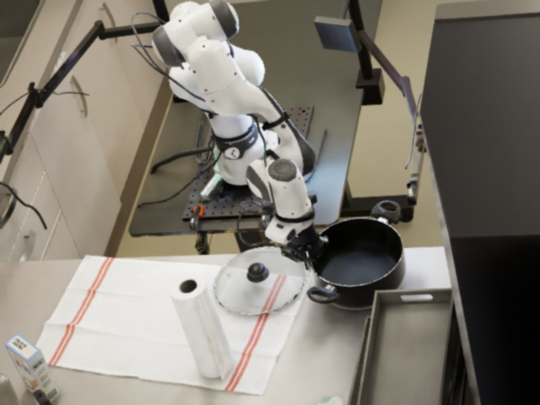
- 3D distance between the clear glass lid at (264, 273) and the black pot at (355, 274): 24 cm
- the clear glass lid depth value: 396 cm
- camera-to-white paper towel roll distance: 365 cm
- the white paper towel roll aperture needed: 9 cm
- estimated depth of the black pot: 393 cm
